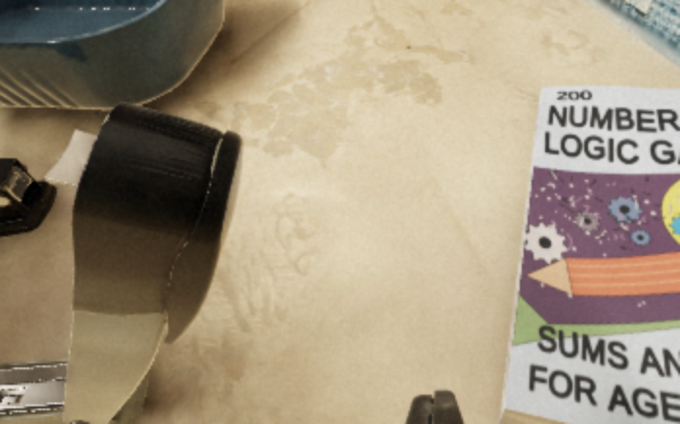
Q: camera distance: the blue container near (98, 0) less than pixel (264, 141)? Reply YES or NO.
A: NO
Q: What's the depth of pixel (165, 243) in this frame, in centimeters? A rough figure will do.
A: 10 centimeters
Q: What distance is there between the blue container near (98, 0) and pixel (620, 284), in centimeters? A rough figure will do.
A: 48 centimeters
Q: How much distance separates the camera from pixel (620, 284), in centimeters? A rough figure will do.
A: 17 centimeters
Q: In terms of distance to the camera, which is greater: pixel (571, 368) or pixel (292, 219)?
A: pixel (292, 219)
Q: Tell me which of pixel (172, 169) and pixel (507, 71) sits nearer to the lens.
A: pixel (172, 169)
